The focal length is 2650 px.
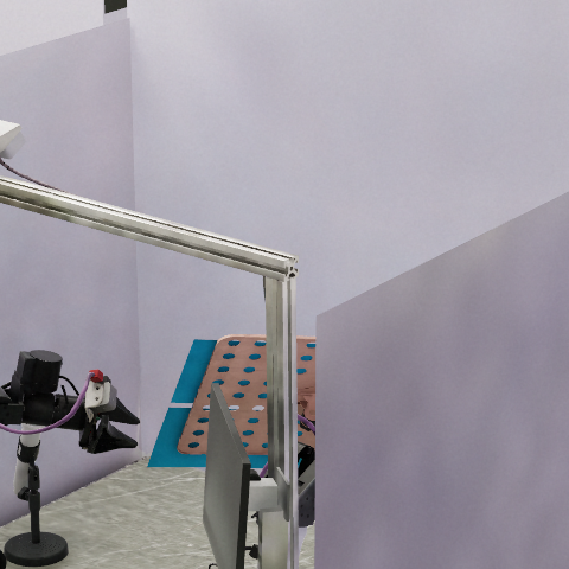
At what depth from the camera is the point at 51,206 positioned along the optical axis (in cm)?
373.9

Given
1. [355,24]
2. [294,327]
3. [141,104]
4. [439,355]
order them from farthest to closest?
[141,104] > [355,24] > [439,355] > [294,327]

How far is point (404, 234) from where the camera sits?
4.69m

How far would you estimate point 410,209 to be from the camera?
15.321 ft

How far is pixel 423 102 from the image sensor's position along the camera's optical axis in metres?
4.59

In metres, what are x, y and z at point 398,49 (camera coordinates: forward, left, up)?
(4.590, -0.198, 0.408)

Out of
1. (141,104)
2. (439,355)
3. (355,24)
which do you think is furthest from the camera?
(141,104)

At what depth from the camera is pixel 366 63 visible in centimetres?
464.4

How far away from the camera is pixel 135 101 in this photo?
197.15 inches

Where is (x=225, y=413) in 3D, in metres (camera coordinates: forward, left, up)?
(3.548, 0.079, -0.172)

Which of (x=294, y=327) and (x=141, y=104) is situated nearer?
(x=294, y=327)

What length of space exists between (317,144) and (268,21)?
0.24 meters

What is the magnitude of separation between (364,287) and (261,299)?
0.25 m

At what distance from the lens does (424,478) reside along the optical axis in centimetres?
379.7

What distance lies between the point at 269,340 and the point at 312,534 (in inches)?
54.99

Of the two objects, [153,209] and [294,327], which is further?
[153,209]

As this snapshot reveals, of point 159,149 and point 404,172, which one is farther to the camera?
point 159,149

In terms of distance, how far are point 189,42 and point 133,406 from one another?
0.77 m

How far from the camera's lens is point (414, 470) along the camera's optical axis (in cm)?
376.8

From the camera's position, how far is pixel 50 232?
4.91 metres

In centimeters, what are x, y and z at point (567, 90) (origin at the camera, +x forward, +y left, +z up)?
(438.1, -46.9, 32.1)

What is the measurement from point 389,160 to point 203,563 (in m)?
0.80

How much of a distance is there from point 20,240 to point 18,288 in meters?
0.09
